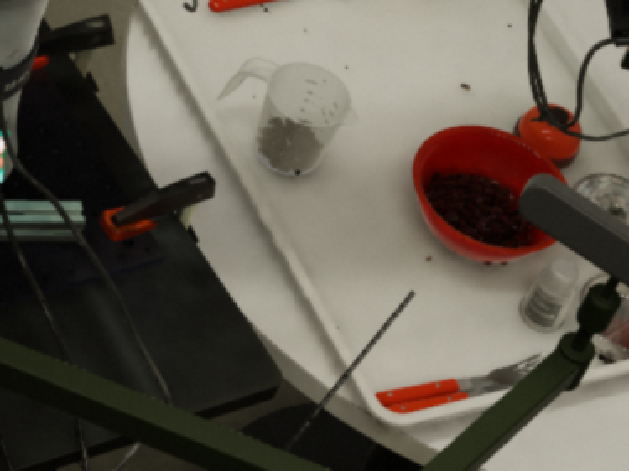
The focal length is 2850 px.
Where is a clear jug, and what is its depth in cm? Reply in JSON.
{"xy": [285, 84], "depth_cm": 274.2}
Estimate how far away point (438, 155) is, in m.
2.776
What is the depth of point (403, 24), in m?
2.944
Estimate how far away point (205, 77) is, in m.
2.793
